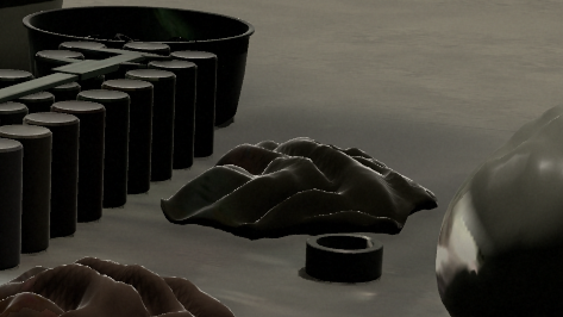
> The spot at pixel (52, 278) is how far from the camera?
around 1.48 meters
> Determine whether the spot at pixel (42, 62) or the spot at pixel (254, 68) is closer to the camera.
the spot at pixel (42, 62)
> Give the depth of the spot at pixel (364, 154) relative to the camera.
around 1.98 meters
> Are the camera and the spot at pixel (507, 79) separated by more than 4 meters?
nope
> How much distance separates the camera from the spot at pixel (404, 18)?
around 2.89 meters
